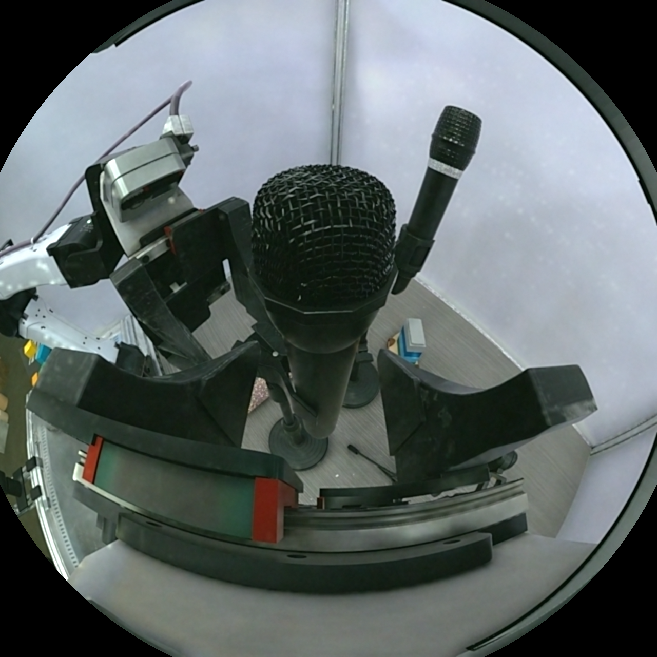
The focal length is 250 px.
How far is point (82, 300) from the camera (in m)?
0.444
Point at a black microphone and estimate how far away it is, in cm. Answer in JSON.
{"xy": [318, 226], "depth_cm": 5.2}
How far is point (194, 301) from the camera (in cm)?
18.7
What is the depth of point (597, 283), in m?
0.293
